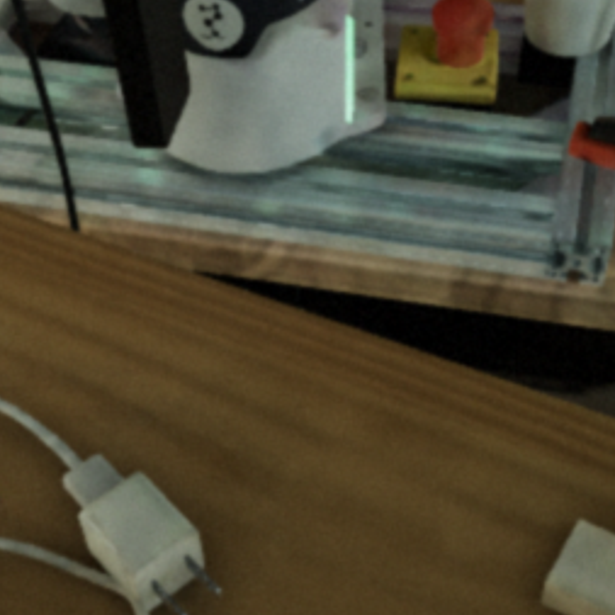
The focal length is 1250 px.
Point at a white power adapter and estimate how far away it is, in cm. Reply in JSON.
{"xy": [130, 526], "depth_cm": 37.3}
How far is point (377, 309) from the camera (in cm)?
89.0
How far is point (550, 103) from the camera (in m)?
0.906
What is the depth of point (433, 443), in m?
0.417
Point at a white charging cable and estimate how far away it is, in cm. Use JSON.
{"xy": [96, 484], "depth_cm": 38.8}
